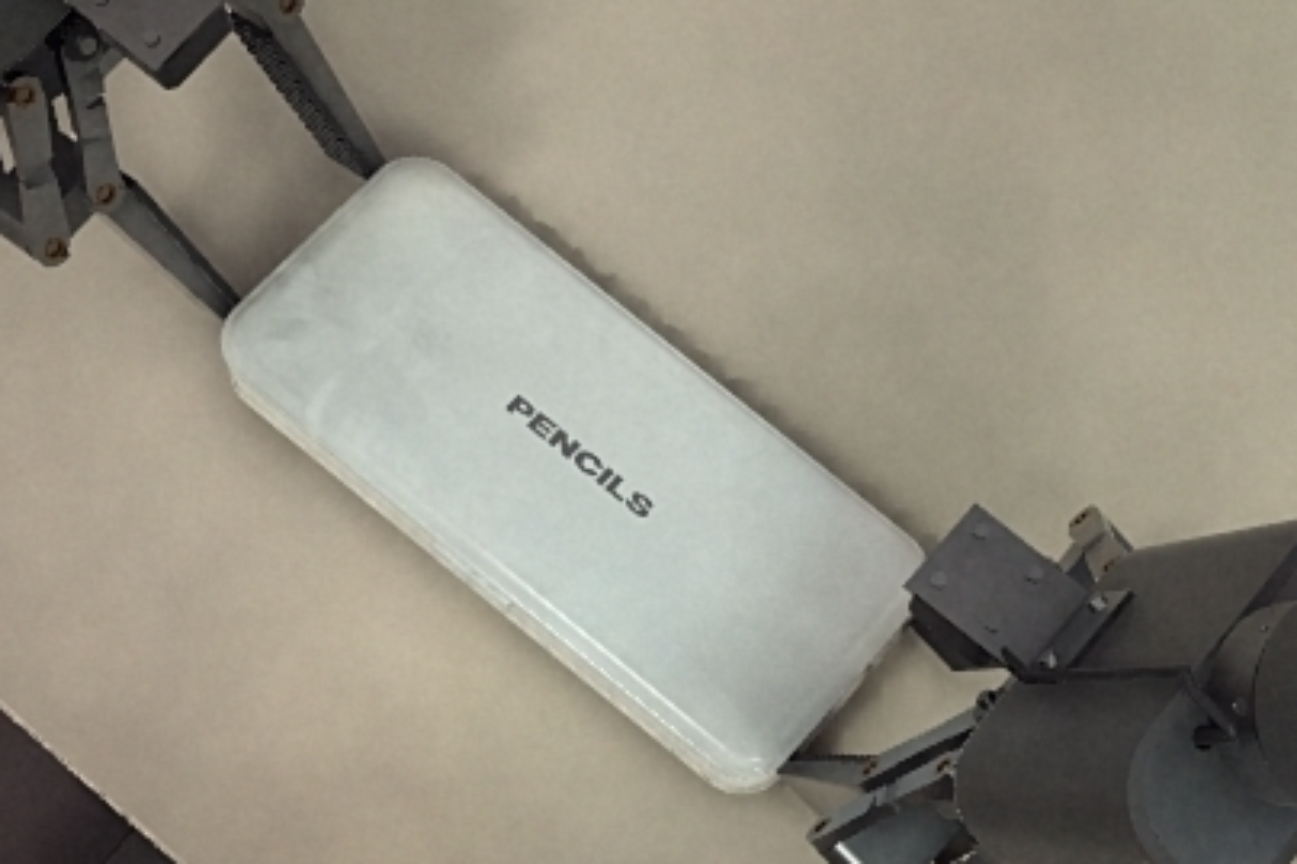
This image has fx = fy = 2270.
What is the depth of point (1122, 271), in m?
0.709
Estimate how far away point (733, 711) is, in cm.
62.1
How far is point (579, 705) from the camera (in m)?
0.645
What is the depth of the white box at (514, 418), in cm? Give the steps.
True span ≈ 20.2 cm
Opposite edges: (302, 244), (850, 693)
Apparent span = √((850 − 302)² + (693 − 244)²) = 708 px
Depth = focal length × true span / apparent span = 2270 × 20.2 / 708 = 64.8 cm
